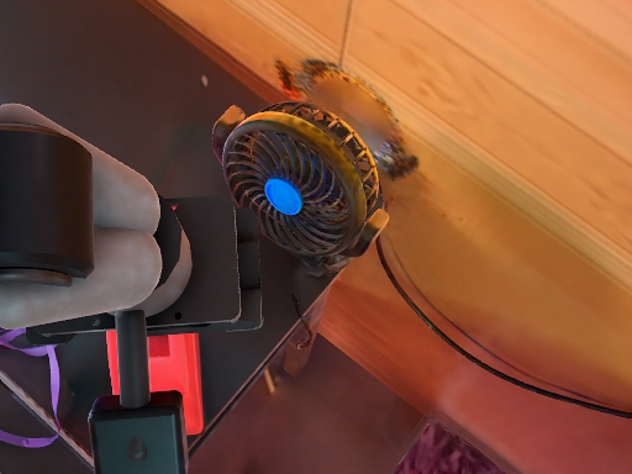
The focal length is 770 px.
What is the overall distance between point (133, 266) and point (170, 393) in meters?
0.081

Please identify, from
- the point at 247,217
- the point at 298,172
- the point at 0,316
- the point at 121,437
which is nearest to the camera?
the point at 0,316

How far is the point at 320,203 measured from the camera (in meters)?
0.533

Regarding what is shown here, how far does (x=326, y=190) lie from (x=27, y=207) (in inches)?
10.92

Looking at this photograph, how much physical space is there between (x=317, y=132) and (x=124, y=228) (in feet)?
0.608

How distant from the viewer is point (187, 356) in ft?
1.708

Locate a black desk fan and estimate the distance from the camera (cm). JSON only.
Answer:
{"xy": [315, 180], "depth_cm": 51.1}

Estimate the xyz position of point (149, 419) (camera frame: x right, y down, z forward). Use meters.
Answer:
(-0.076, 0.083, 0.353)

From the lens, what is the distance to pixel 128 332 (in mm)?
356

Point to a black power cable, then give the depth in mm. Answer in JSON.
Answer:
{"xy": [404, 295], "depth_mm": 793}

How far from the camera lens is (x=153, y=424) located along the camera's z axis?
1.162 ft

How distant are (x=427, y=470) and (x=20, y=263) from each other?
988 millimetres

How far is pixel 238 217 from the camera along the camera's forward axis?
0.427m

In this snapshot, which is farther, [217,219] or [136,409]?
[217,219]

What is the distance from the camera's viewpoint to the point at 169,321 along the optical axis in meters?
0.382

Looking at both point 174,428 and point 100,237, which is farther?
point 174,428

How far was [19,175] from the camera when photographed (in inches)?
10.55

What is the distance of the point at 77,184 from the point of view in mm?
284

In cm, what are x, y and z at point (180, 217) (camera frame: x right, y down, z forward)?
(-6.9, -1.0, 39.6)
